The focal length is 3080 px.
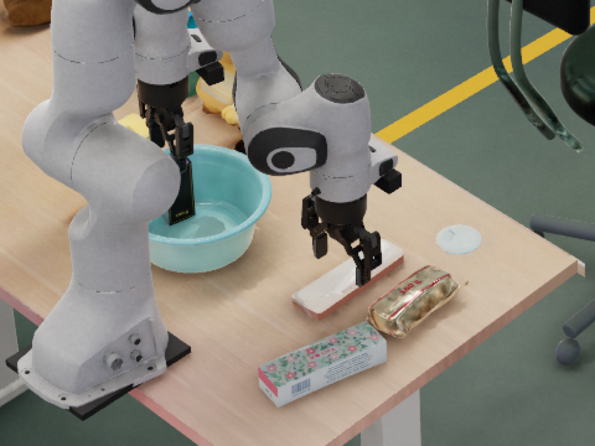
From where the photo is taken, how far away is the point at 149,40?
4.392m

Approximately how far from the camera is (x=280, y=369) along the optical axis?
430.4 cm

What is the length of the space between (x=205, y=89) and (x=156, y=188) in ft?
2.269

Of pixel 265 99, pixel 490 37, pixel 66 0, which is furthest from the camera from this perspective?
pixel 490 37

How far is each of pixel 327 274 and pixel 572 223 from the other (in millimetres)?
1213

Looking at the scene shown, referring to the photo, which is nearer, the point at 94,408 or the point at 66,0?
the point at 66,0

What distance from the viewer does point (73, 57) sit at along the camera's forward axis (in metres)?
4.043

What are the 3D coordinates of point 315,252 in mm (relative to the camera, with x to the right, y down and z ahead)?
(26, 42, 4488)

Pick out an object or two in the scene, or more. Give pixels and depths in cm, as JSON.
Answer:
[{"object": "round disc", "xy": [461, 240], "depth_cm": 456.4}, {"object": "floral long box", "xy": [291, 379], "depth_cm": 428.8}, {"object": "gold snack packet", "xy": [417, 294], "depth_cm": 441.5}]

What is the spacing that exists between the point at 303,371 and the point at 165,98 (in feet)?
1.519

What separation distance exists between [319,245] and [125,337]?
1.130 feet

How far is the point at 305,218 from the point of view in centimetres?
446.4

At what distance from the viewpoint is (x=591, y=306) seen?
542.7cm

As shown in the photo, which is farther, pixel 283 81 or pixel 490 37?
pixel 490 37

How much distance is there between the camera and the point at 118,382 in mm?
4332

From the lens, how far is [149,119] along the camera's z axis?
4541mm

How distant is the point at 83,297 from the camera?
14.122 feet

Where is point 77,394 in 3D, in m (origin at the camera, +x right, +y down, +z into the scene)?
(-0.308, 0.241, 4.315)
